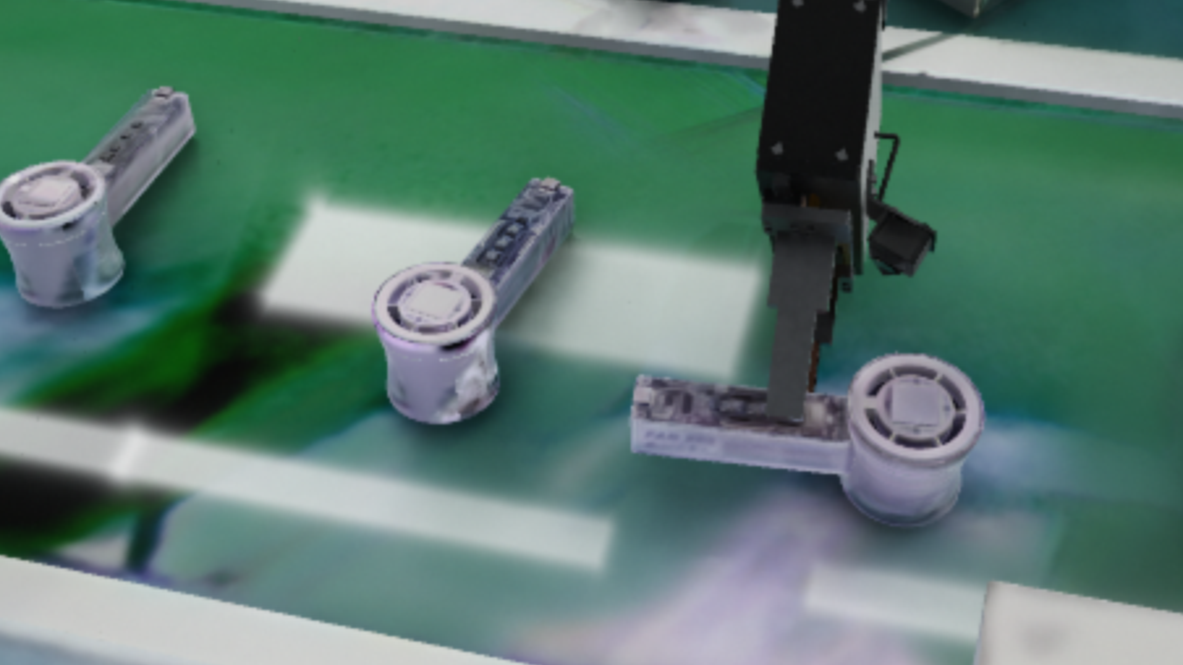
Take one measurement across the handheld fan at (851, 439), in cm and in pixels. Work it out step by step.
True span ≈ 14.9 cm
Opposite edges: (630, 439), (978, 439)
Span in the image = 978 − 630 = 348 px
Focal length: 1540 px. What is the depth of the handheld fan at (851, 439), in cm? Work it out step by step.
Distance from the camera = focal length × true span ÷ span in the image = 1540 × 14.9 ÷ 348 = 65.9 cm
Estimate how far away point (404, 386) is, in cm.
72.0
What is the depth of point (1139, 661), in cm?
45.7
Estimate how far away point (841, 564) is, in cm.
66.7
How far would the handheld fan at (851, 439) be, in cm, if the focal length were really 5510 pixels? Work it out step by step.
Distance from the camera = focal length × true span ÷ span in the image = 5510 × 14.9 ÷ 348 = 235.9 cm
